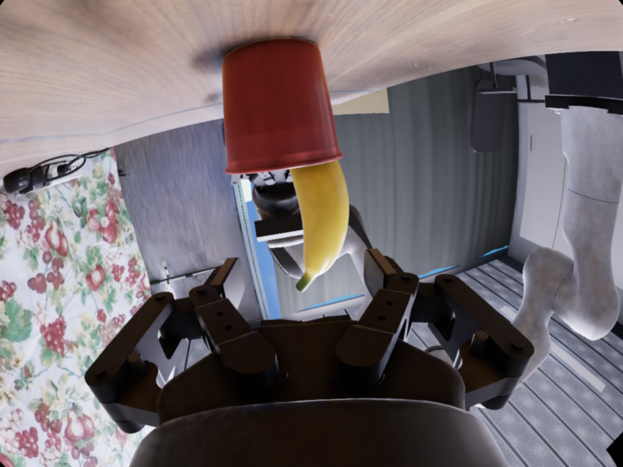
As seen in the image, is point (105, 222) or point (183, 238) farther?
point (183, 238)

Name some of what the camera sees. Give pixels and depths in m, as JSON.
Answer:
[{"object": "yellow banana", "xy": [316, 194], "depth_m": 0.178}, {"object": "red cup", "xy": [257, 105], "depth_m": 0.148}, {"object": "black adapter", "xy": [15, 177], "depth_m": 0.239}, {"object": "white box", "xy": [74, 167], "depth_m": 0.441}]

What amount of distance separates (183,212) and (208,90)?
5.425ft

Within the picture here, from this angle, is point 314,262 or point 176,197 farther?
point 176,197

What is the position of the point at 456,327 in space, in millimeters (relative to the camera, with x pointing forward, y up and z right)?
(86, -35, 54)

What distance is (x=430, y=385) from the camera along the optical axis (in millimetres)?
54

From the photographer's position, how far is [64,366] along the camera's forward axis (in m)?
0.333

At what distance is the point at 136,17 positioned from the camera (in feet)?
0.227

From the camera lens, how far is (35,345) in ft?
0.905

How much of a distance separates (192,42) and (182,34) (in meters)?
0.015

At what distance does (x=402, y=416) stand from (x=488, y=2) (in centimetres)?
16.2

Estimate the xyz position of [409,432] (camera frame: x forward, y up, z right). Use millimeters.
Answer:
(23, -22, 11)

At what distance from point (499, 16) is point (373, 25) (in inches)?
3.06

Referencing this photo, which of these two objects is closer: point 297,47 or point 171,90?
point 297,47

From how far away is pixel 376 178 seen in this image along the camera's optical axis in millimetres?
1912

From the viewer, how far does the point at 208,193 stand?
1710mm

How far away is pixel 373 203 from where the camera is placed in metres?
1.972

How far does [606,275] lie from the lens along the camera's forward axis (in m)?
0.239
